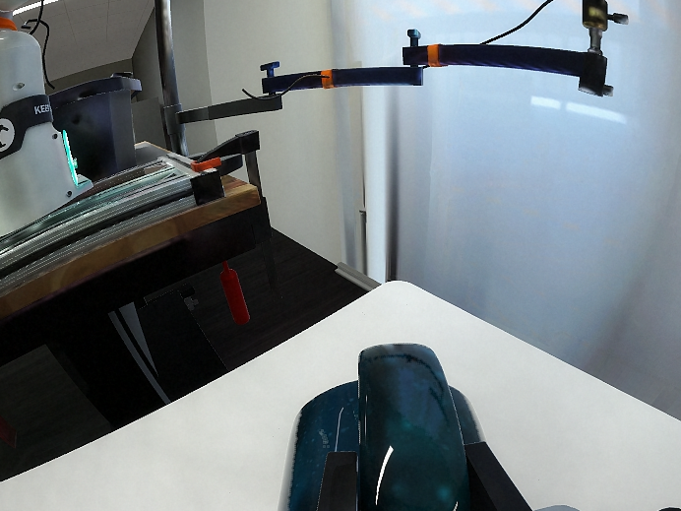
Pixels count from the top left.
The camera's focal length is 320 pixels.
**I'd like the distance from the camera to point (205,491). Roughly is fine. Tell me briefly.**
15 centimeters.

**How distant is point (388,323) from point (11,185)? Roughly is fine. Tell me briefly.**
Straight line: 44 centimeters.

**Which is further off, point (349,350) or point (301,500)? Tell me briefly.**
Looks like point (349,350).

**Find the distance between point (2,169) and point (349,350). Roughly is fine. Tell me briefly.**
Roughly 43 centimeters in a straight line.

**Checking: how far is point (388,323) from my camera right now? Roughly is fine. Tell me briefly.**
Estimated at 29 centimeters.

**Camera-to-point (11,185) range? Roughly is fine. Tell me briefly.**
22 centimeters.

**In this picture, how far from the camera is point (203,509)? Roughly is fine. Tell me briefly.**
Somewhere near 14 centimeters.

